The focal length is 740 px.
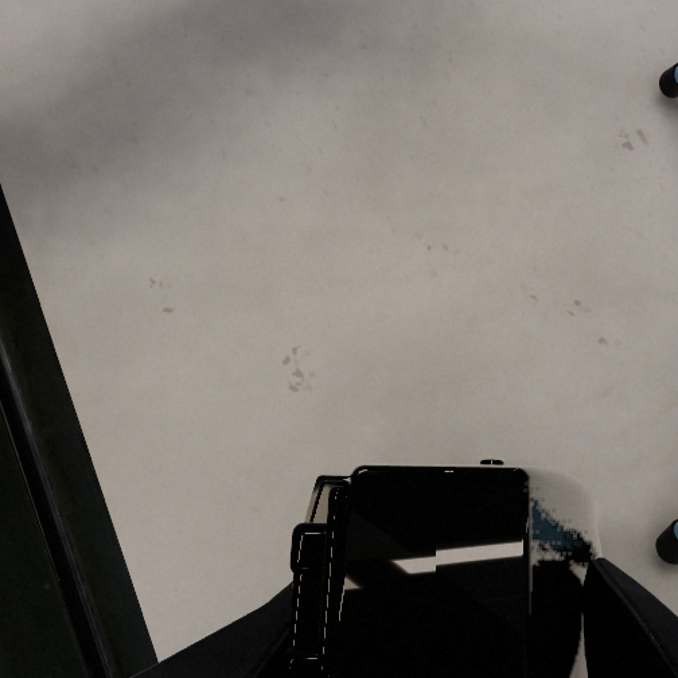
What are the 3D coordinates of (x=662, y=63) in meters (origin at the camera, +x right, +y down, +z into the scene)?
(0.195, -0.164, 0.435)

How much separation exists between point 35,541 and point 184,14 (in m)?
0.324

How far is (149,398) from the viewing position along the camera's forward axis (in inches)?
16.14

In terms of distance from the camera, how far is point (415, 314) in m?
0.402

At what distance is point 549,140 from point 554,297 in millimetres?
99

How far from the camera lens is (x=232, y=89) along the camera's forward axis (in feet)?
1.561

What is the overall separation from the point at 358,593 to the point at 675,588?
0.299 m

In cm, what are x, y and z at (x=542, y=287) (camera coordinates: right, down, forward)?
(11.2, -2.8, 39.5)

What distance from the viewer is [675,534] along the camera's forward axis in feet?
1.016

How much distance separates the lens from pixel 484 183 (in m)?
0.424

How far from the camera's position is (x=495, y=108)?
44.2 centimetres

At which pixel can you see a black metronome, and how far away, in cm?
(460, 675), 8.3 cm

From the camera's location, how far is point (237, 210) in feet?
1.457

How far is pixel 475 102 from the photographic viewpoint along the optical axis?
1.461 ft

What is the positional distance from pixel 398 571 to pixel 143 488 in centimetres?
32.5
